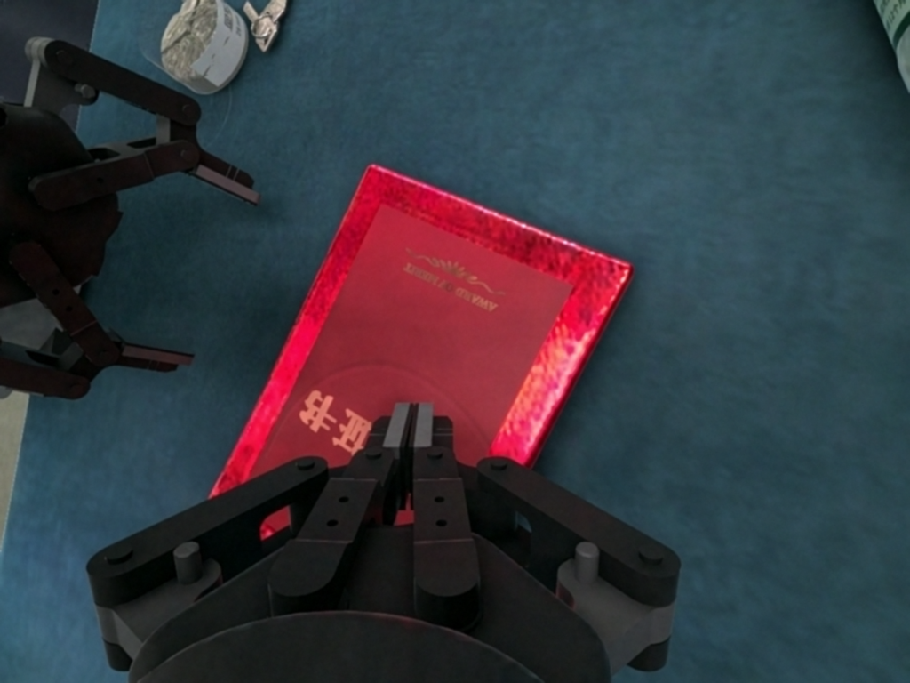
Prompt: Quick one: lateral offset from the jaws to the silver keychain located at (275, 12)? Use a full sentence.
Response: The horizontal offset in the image from the tool tip to the silver keychain located at (275, 12) is 0.099 m left.

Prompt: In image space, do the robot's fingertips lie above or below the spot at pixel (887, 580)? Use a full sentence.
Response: In the shot, the robot's fingertips are above the spot at pixel (887, 580).

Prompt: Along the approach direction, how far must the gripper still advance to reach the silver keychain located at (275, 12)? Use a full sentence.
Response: The along-axis distance from the fingertips to the silver keychain located at (275, 12) works out to 0.212 m.

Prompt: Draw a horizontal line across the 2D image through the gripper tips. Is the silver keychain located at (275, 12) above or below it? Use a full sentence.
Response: In the 2D image, the silver keychain located at (275, 12) is above the gripper tips.

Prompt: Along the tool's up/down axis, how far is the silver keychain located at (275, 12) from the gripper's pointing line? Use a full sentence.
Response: Looking through the wrist camera, the vertical separation between the gripper's forward line and the silver keychain located at (275, 12) is 0.189 m up.

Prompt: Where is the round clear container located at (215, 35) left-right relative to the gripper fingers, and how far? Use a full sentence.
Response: Measured left/right from the fingertips, the round clear container located at (215, 35) sits 0.133 m left.

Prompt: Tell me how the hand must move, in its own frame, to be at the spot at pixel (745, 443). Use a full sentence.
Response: To bring the fingertips to the spot at pixel (745, 443), the gripper must move 0.131 m right, 0.013 m down and 0.019 m forward.

